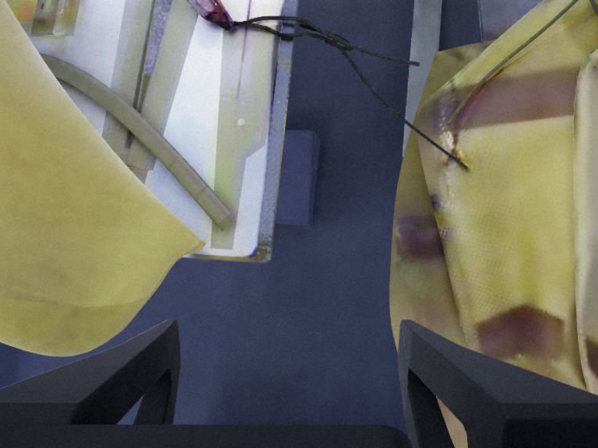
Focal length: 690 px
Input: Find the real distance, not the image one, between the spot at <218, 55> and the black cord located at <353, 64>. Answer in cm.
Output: 12.4 centimeters.
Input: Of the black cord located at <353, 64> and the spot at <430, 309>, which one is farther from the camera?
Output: The spot at <430, 309>.
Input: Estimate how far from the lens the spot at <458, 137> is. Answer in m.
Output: 0.748 meters.
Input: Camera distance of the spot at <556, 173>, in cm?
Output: 69.5 centimeters.
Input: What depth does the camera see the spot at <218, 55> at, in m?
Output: 0.573 meters.
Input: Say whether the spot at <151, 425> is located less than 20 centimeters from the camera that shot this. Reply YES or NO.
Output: YES.
